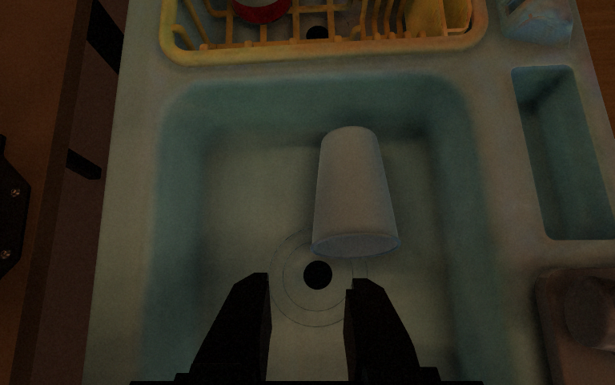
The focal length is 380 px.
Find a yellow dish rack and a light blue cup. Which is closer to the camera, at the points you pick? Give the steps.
Yellow dish rack: at (451, 19), depth ≈ 22.7 cm
Light blue cup: at (357, 219), depth ≈ 19.3 cm
Compare the depths: 19.3 < 22.7
Answer: light blue cup
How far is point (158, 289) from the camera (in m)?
0.189
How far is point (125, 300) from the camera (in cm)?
17.7
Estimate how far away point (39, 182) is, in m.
0.312
